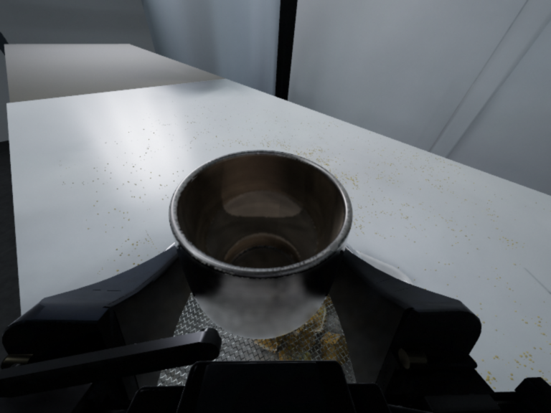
the point at (526, 286) range from camera (centimeters): 23
the metal cup at (253, 239) depth from viewpoint (centimeters): 14
the point at (257, 232) camera distance (centimeters): 14
deeper object, the point at (31, 101) vs the point at (206, 67): point at (206, 67)
the point at (550, 310) z-depth (centimeters): 21
deeper object, the point at (151, 309) vs the point at (542, 8): point at (542, 8)
